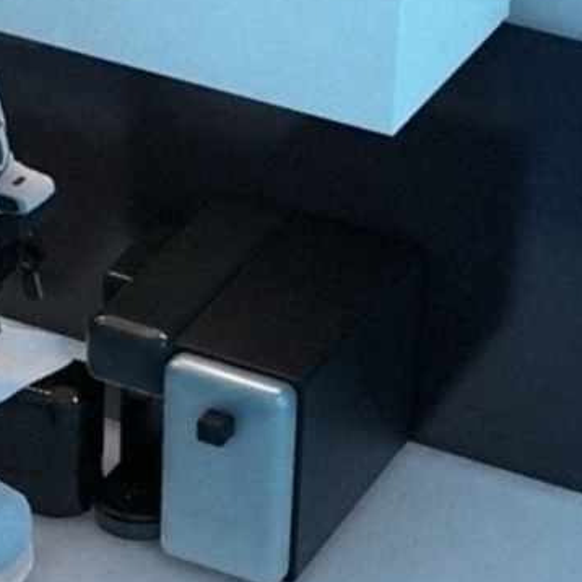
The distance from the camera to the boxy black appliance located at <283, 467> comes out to 3.70m.
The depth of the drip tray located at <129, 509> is 3.89m.
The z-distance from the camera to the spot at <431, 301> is 3.99m.
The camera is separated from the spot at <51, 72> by 4.09m.
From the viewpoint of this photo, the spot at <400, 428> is 4.06m away.
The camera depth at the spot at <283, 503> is 3.74m.
